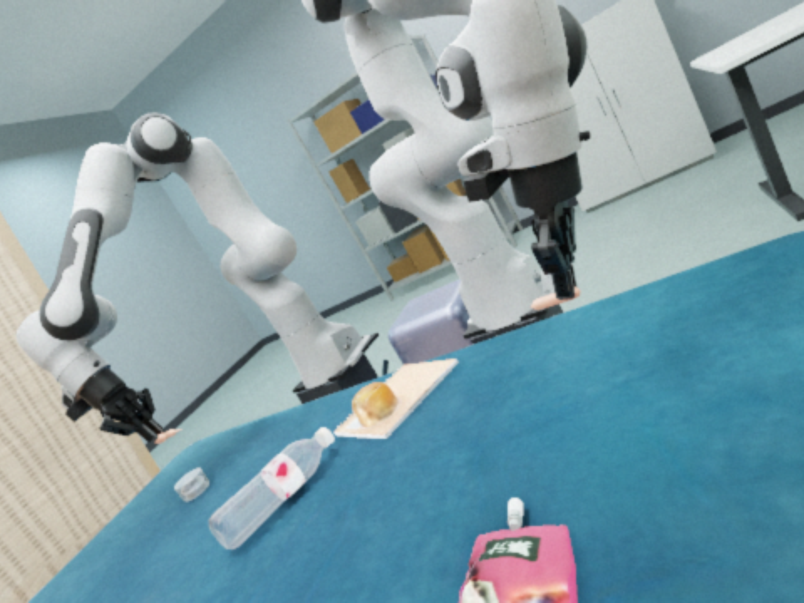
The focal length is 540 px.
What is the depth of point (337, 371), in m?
1.284
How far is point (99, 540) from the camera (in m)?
1.141
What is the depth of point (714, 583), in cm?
38.3
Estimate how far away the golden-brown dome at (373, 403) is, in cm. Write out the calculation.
Real span ~ 7.5 cm
Endpoints: (358, 420), (389, 388)
Span in pixels = sqrt((389 - 358)**2 + (420 - 388)**2) = 45 px
Depth = focal length * real span / span in pixels = 540 * 7.5 / 45 = 90.0 cm
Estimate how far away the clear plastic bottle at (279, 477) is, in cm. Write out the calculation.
Real span ~ 21.4 cm
Endpoints: (217, 539), (321, 438)
Span in pixels = sqrt((321 - 217)**2 + (539 - 438)**2) = 145 px
Depth = focal length * real span / span in pixels = 540 * 21.4 / 145 = 79.7 cm
